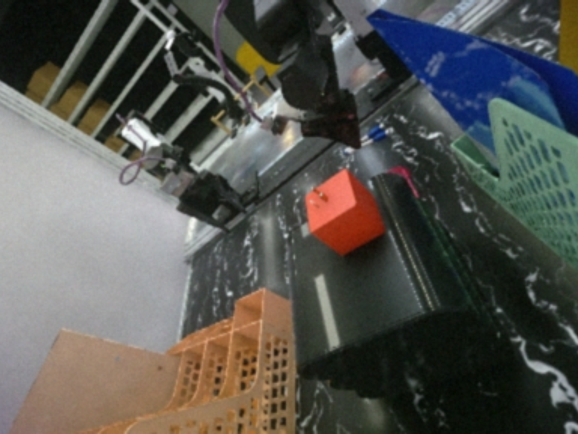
[request] Which is farther away in this picture, the drawer box at (390, 299) or the orange file rack at (256, 315)?
[reply] orange file rack
[request] Need the closer of the orange red box at (358, 222) and the blue folder at (453, 59) to the camera.
[reply] blue folder
[request] the camera and pixel (307, 172) less than 200cm apart?
[reply] yes
